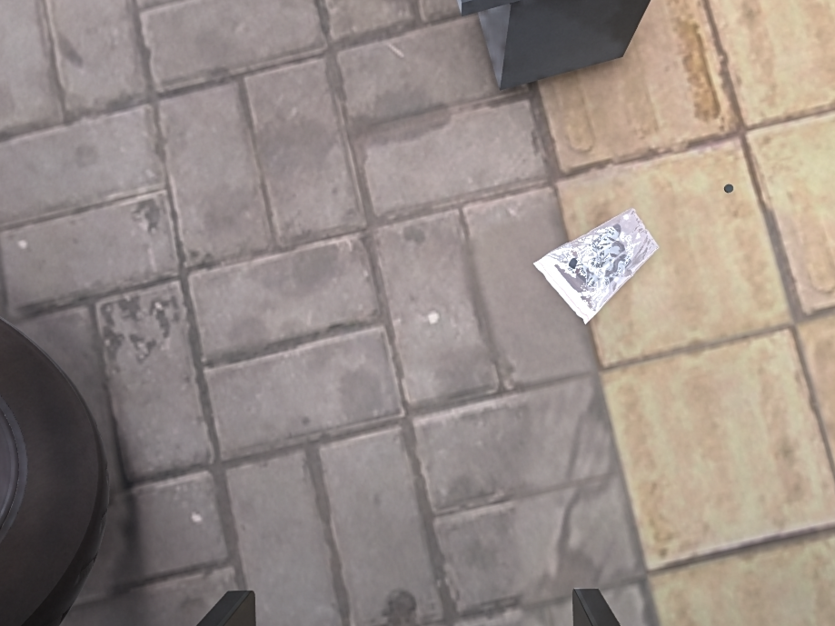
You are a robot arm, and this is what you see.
**how far the spot at (333,434) from gripper fingers**
The gap is 381 millimetres.

**how far the spot at (524,560) from gripper fingers**
The gap is 386 millimetres.

**how far the spot at (561,479) from gripper fingers**
The gap is 380 millimetres.

